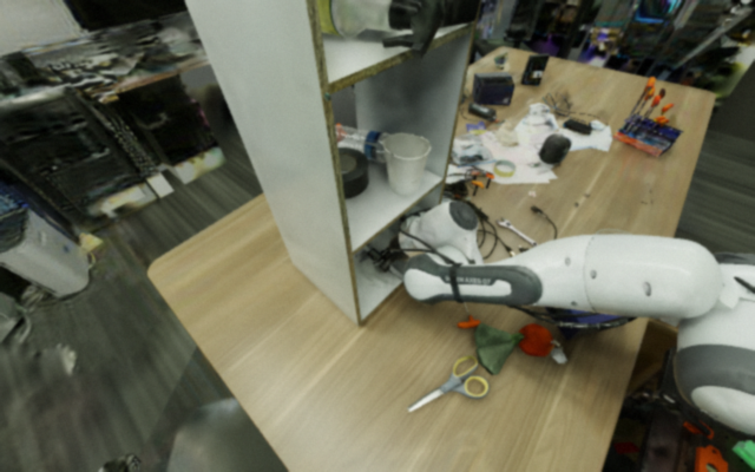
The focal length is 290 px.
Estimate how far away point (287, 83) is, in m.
0.351
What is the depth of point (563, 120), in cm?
143.9
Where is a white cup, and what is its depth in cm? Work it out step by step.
Pixel: (402, 174)
Endpoints: (406, 133), (406, 197)
Size in the image = 197 - 133 = 64 px
Real size ≈ 13.0 cm
Distance from the camera = focal length * real size / size in the image = 290 * 13.0 / 64 = 58.9 cm
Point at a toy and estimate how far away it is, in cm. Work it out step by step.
Pixel: (497, 341)
Endpoints: (475, 349), (562, 349)
Size in the image = 562 - 475 = 87 px
Real size ≈ 22.1 cm
Distance from the camera = focal length * real size / size in the image = 290 * 22.1 / 87 = 73.7 cm
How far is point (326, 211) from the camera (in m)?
0.491
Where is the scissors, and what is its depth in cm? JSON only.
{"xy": [458, 386], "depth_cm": 67.4}
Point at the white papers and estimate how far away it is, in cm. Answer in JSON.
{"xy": [524, 155], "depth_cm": 125.8}
